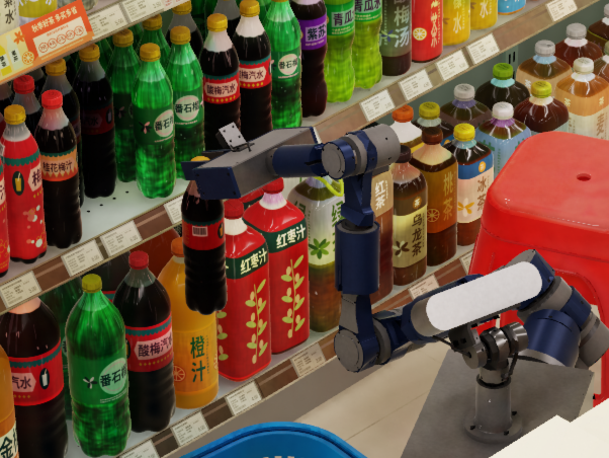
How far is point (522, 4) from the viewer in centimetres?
470.7

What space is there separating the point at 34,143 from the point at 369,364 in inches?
22.55

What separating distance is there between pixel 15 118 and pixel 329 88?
645mm

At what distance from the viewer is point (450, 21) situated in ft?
15.07

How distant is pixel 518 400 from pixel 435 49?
1.30 meters

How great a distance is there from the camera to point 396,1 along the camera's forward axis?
4461 mm

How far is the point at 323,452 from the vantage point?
4.24 metres

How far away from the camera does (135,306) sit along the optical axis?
14.088ft

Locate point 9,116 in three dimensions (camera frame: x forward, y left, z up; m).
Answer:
(3.977, 0.407, 0.156)

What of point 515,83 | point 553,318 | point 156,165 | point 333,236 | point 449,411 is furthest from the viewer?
point 515,83

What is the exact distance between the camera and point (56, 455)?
14.138ft

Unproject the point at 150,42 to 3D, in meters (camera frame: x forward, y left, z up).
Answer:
(4.214, 0.226, 0.273)

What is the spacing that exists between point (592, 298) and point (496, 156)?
289 mm

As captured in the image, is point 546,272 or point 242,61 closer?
point 546,272

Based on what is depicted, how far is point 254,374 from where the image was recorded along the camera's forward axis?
4.54 meters

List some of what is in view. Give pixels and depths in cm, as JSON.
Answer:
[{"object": "large green bottle", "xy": [103, 394], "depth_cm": 429.8}]

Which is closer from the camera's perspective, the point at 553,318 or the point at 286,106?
the point at 553,318

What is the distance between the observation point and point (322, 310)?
461.7 centimetres
